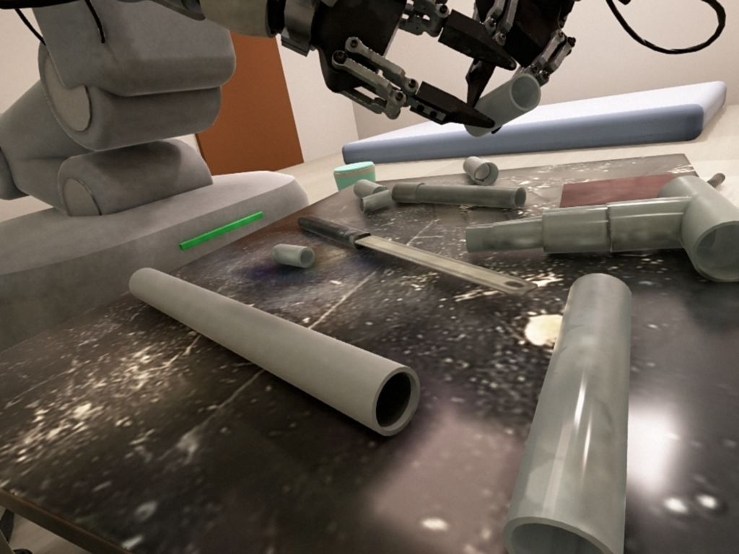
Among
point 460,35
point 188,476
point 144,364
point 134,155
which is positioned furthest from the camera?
point 134,155

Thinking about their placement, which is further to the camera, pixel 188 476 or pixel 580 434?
pixel 188 476

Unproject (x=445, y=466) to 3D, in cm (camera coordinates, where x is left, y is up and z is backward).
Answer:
(-2.6, -6.5, -15.4)

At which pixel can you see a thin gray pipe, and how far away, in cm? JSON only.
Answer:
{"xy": [398, 192], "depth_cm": 53.9}

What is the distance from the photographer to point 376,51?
0.298 meters

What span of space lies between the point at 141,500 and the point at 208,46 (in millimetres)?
602

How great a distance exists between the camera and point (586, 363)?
150mm

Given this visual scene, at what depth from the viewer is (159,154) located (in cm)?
72.4

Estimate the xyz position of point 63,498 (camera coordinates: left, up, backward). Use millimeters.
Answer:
(118, -86, -172)

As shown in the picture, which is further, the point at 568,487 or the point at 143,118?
the point at 143,118

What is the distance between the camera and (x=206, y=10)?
297mm

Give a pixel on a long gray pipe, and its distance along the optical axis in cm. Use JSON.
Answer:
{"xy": [386, 392], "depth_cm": 18.8}

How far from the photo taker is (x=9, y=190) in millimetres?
822

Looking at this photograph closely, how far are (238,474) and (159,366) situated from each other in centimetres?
12.0

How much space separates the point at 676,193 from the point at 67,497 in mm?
363

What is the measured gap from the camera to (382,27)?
0.986ft

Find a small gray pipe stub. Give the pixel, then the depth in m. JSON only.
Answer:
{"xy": [283, 254], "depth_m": 0.384}

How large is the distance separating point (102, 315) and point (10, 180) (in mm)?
658

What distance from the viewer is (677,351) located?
189 mm

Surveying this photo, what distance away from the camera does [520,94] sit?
32.4 cm
